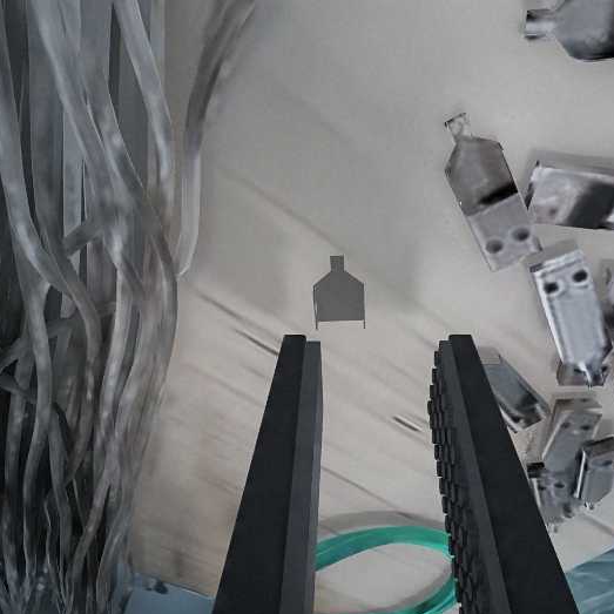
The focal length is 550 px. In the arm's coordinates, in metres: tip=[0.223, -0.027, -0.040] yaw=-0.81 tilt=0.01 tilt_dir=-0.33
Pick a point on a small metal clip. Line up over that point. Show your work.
Small metal clip: pixel (338, 287)
Spot straight below the gripper: (371, 304)
Gap right in the image ≈ -0.008 m
Gap up in the image ≈ 0.006 m
Image right, in the arm's axes = (cos(yaw), sin(yaw)) = (cos(-0.81), sin(-0.81)) = (0.689, -0.724)
Image up, in the arm's axes = (-sin(yaw), cos(yaw)) = (0.724, 0.689)
Move = gap right × image right + gap up × image up = -0.008 × (0.689, -0.724) + 0.006 × (0.724, 0.689) = (-0.001, 0.010) m
Goal = tip + move = (0.223, -0.027) + (-0.001, 0.010) = (0.222, -0.017) m
Distance to move = √((-0.001)² + 0.010²) = 0.010 m
Lined up already (within 0.02 m)? 0.010 < 0.02, so yes
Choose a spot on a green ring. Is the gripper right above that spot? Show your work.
Green ring: pixel (364, 542)
Spot straight below the gripper: (371, 304)
Gap right in the image ≈ 0.000 m
Gap up in the image ≈ -0.094 m
Image right, in the arm's axes = (cos(yaw), sin(yaw)) = (cos(-0.81), sin(-0.81)) = (0.689, -0.724)
Image up, in the arm's axes = (-sin(yaw), cos(yaw)) = (0.724, 0.689)
Move = gap right × image right + gap up × image up = 0.000 × (0.689, -0.724) + (-0.094) × (0.724, 0.689) = (-0.068, -0.065) m
Goal = tip + move = (0.223, -0.027) + (-0.068, -0.065) = (0.155, -0.092) m
Distance to move = √((-0.068)² + (-0.065)²) = 0.094 m
Lined up (within 0.02 m)? 0.094 ≥ 0.02, so no
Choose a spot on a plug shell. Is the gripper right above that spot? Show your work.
Plug shell: pixel (503, 200)
Spot straight below the gripper: (371, 304)
Gap right in the image ≈ 0.026 m
Gap up in the image ≈ 0.030 m
Image right, in the arm's axes = (cos(yaw), sin(yaw)) = (cos(-0.81), sin(-0.81)) = (0.689, -0.724)
Image up, in the arm's axes = (-sin(yaw), cos(yaw)) = (0.724, 0.689)
Move = gap right × image right + gap up × image up = 0.026 × (0.689, -0.724) + 0.030 × (0.724, 0.689) = (0.040, 0.002) m
Goal = tip + move = (0.223, -0.027) + (0.040, 0.002) = (0.263, -0.025) m
Distance to move = √(0.040² + 0.002²) = 0.040 m
Lined up (within 0.02 m)? 0.040 ≥ 0.02, so no
